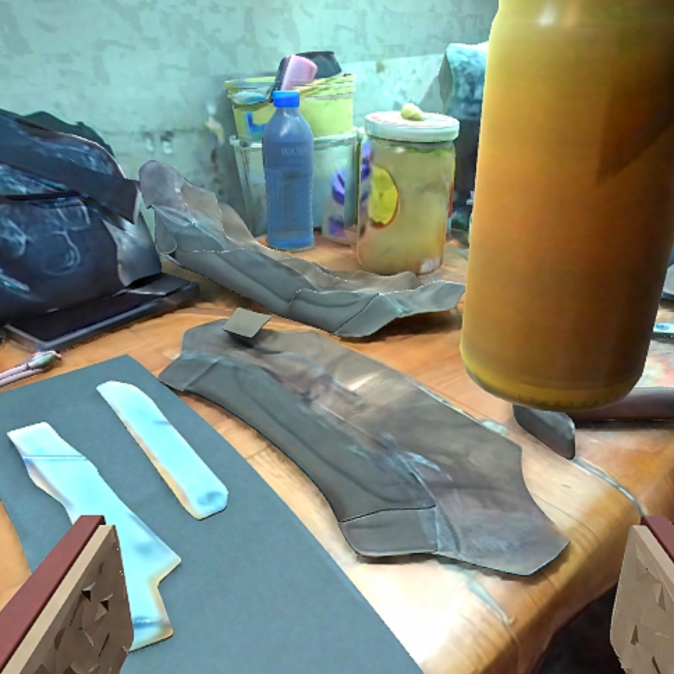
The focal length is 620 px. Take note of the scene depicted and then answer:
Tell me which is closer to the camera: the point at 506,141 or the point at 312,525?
the point at 506,141

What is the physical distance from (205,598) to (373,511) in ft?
0.349

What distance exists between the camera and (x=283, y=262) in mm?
661

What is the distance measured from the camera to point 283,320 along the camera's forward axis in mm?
614

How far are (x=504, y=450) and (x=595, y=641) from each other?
3.012ft

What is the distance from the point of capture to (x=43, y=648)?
0.230 ft

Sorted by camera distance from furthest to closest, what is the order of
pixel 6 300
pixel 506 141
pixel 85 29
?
1. pixel 85 29
2. pixel 6 300
3. pixel 506 141

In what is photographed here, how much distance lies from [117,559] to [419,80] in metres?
1.172

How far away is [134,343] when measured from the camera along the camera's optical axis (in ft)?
1.872

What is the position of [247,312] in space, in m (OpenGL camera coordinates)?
(-0.082, 0.022, -0.575)

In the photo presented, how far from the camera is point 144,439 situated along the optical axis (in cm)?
43.1

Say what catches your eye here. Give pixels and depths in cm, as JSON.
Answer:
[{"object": "orange-yellow glue jar", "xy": [553, 99], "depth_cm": 16.1}, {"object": "dark wrinkled strip", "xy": [198, 236], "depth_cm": 66.2}, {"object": "blue plastic water bottle", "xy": [290, 206], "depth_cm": 76.8}, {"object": "yellowish lidded container", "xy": [387, 206], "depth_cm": 67.9}]

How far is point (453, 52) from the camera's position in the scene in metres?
0.791

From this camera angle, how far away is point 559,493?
15.17 inches

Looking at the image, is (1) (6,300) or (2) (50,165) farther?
(2) (50,165)

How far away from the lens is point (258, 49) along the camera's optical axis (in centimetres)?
89.1

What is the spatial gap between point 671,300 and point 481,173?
0.545 meters

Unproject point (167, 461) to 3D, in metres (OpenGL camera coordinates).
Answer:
(-0.111, -0.083, -0.408)
